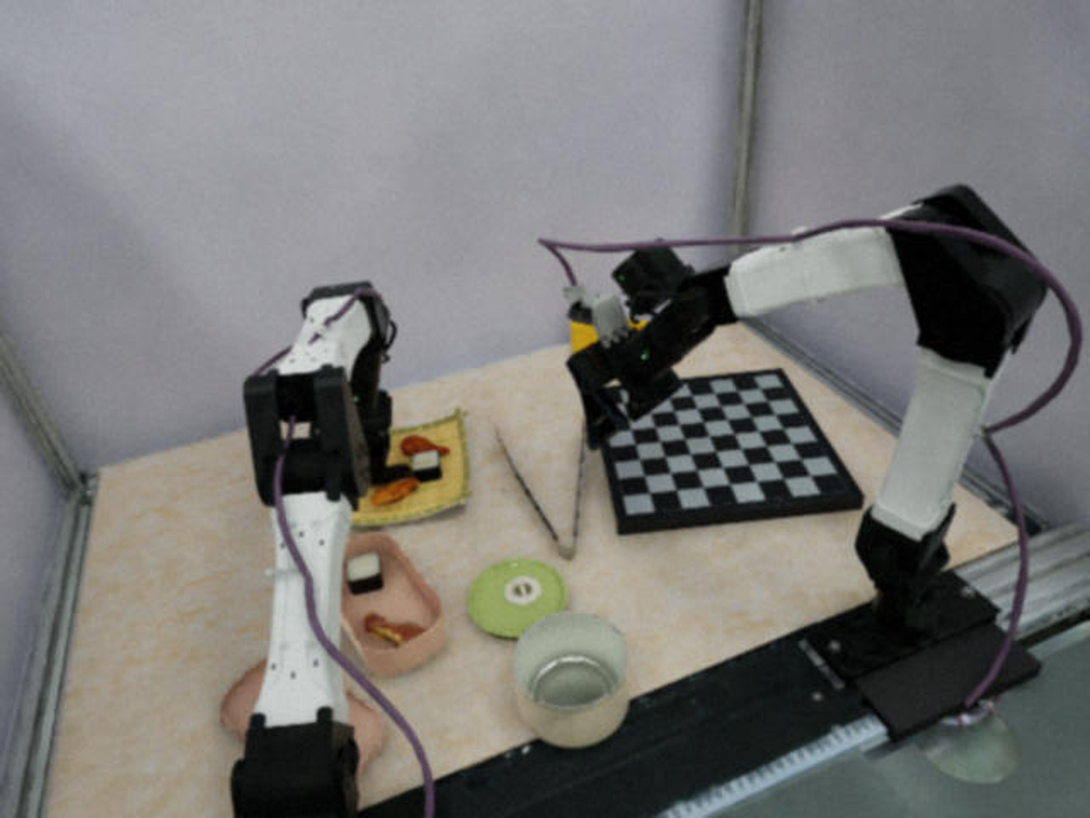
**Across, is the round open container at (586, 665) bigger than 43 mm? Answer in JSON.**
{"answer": true}

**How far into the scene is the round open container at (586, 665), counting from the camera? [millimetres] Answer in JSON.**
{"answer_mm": 800}

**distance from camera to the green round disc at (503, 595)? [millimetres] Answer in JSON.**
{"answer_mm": 887}

